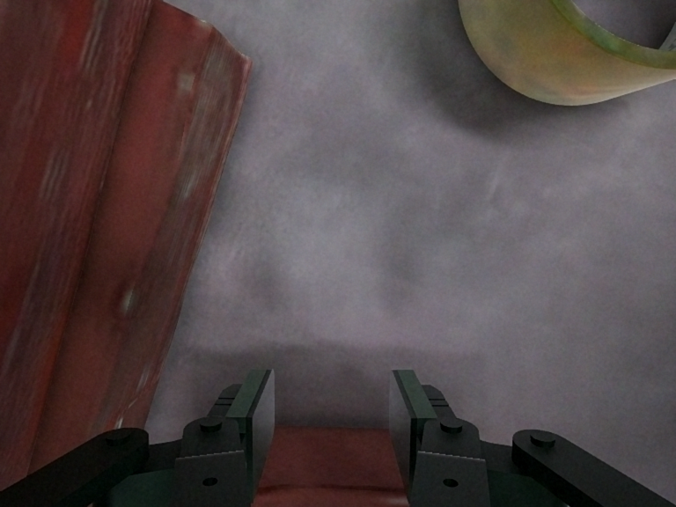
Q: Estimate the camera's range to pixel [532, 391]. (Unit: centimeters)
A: 19.9 centimeters from the camera.
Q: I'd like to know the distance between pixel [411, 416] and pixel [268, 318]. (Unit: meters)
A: roughly 0.089 meters
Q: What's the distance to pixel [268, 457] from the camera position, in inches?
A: Depth: 6.8 inches.
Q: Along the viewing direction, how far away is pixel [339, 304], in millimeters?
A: I'd estimate 193 millimeters.
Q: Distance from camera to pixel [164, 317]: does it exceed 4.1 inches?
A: Yes.
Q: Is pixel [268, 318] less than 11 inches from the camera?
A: Yes.
